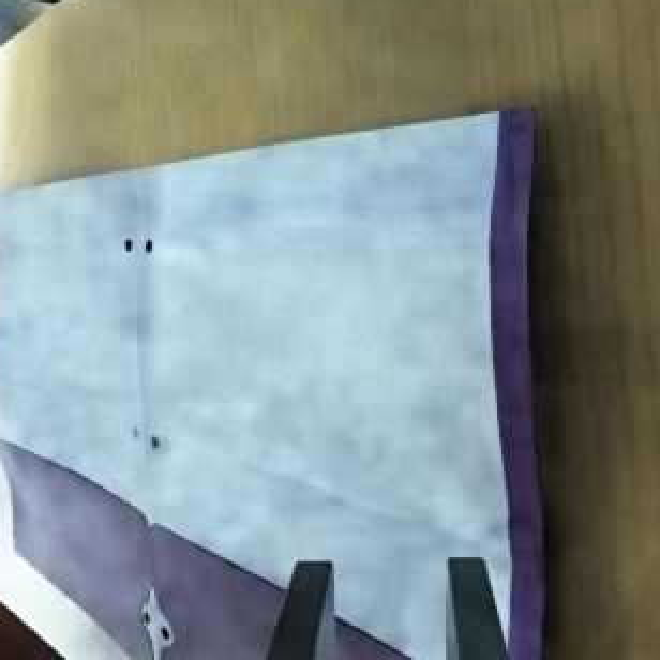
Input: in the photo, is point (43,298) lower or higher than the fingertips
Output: higher
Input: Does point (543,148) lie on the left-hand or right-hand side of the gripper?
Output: right
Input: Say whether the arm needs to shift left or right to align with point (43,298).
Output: left
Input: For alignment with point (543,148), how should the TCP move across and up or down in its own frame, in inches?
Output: 1.8 in to the right, 3.8 in up
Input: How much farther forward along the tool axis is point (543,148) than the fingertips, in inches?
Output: 2.7 in
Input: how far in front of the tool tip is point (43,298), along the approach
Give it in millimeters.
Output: 301 mm
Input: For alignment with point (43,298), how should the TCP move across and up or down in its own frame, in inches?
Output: 9.7 in to the left, 1.0 in up
